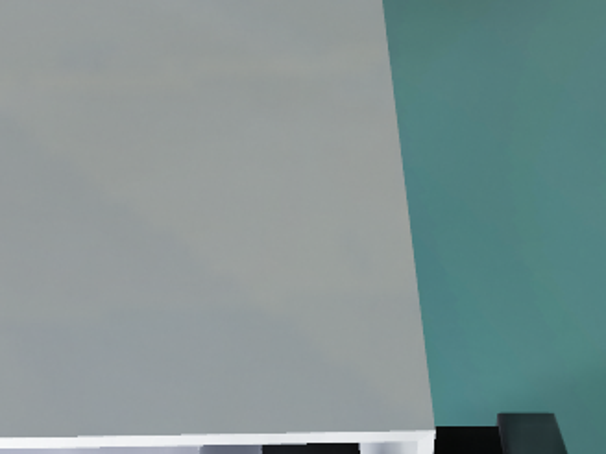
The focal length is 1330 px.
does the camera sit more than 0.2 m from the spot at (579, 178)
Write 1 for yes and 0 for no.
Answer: 1
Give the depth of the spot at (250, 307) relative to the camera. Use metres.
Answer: The spot at (250, 307) sits about 0.081 m away.
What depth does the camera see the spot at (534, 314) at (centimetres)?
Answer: The camera is 45.1 cm from the spot at (534, 314).
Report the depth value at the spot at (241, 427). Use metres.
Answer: Depth: 0.075 m.
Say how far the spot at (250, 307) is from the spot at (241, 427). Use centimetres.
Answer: Approximately 0.9 cm.
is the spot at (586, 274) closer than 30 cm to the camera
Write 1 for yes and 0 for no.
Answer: 0
